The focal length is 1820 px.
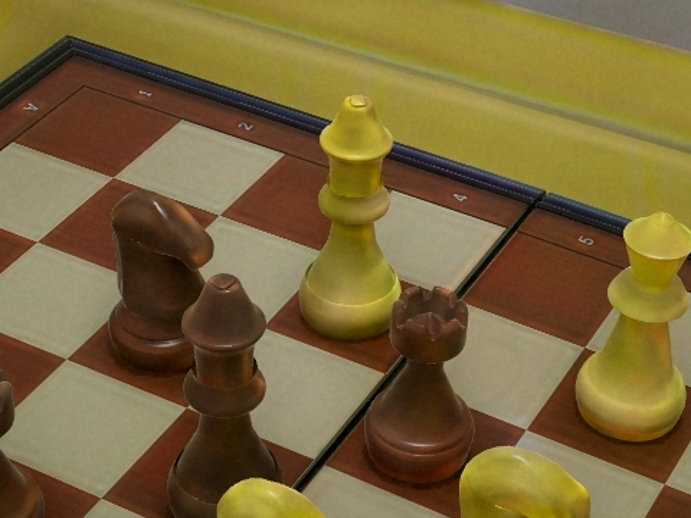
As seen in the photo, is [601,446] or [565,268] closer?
[601,446]

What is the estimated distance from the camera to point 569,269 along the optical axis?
0.477 metres

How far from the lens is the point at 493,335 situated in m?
0.454

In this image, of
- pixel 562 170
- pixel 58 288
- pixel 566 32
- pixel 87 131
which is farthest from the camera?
pixel 566 32

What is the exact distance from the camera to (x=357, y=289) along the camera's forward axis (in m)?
0.445

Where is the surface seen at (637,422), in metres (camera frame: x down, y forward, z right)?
(0.038, 0.421, 0.067)

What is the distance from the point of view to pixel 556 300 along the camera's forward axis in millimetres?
467

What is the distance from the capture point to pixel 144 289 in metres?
0.429

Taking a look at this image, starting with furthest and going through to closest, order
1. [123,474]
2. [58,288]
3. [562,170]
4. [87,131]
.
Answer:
[562,170] > [87,131] > [58,288] > [123,474]

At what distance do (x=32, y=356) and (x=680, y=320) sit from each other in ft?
0.534

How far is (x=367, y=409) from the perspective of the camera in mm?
431

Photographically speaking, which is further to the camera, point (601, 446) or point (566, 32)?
point (566, 32)

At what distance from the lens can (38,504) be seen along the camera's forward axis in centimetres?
38.9

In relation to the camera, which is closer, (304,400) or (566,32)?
(304,400)

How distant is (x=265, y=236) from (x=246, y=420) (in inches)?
4.16

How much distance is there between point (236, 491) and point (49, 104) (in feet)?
0.706

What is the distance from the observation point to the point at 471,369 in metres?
0.444

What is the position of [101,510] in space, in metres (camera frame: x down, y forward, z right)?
(0.055, 0.401, -0.054)

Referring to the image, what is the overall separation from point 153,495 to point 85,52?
0.194 meters

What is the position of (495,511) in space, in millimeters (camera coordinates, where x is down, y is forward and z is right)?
(50, 360, 30)

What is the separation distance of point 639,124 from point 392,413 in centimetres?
21.1

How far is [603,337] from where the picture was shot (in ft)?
1.495

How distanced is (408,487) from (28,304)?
0.113 meters
